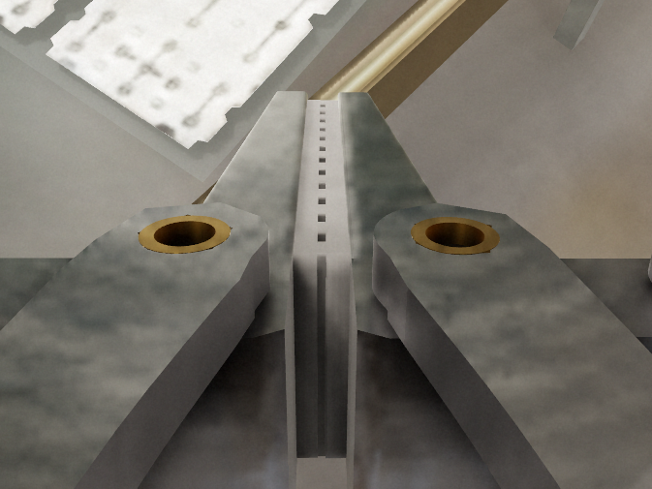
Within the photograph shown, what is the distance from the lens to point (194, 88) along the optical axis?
160mm

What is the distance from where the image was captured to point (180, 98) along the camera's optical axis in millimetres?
159

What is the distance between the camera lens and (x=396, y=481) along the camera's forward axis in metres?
0.048

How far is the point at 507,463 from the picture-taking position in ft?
0.097

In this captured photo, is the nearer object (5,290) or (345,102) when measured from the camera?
(5,290)

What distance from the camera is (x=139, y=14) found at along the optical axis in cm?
16.8

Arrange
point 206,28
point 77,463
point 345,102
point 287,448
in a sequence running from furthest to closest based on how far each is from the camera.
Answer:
point 206,28, point 345,102, point 287,448, point 77,463

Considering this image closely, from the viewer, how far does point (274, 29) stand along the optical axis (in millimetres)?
167

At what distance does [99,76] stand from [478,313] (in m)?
0.146

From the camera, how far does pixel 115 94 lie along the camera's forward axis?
6.26 inches

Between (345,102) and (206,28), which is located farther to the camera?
(206,28)

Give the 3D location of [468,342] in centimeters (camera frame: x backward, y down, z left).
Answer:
(-3.4, 0.5, -0.7)

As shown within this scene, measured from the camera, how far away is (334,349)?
5.8cm

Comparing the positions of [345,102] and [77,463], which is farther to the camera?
[345,102]

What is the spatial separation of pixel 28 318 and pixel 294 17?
14.6 cm

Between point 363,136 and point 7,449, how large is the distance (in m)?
0.061

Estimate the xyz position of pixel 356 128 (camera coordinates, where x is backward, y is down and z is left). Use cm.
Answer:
(-8.5, -1.5, -0.4)

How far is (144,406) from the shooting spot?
3.0 centimetres

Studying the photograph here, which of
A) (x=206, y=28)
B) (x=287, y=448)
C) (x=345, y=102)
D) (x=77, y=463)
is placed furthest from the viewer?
(x=206, y=28)

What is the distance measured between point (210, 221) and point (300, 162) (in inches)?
1.14

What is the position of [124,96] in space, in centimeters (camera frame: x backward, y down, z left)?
(-15.9, -3.5, 4.7)

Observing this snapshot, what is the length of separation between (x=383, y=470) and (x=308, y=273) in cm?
1.6

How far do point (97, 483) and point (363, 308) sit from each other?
2.2 cm
